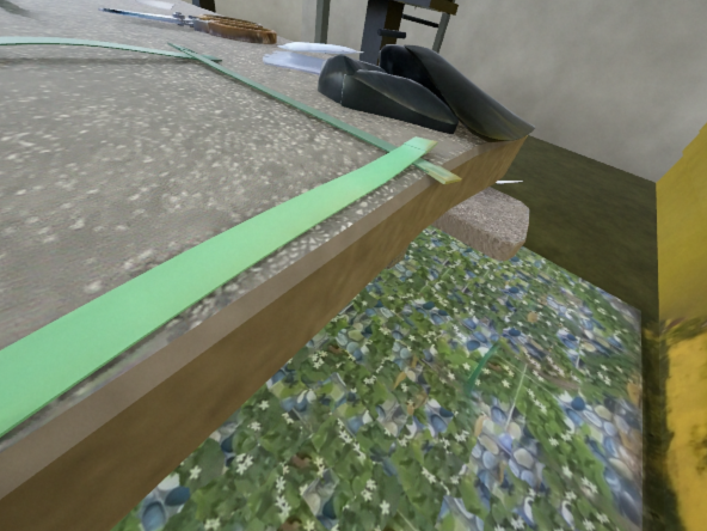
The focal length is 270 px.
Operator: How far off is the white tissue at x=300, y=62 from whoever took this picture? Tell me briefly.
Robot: The white tissue at x=300, y=62 sits 33.1 cm from the camera.
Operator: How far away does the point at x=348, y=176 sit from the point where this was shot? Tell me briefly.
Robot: The point at x=348, y=176 lies at roughly 13.7 cm from the camera.
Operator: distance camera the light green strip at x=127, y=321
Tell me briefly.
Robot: The estimated depth of the light green strip at x=127, y=321 from the camera is 6.5 cm.
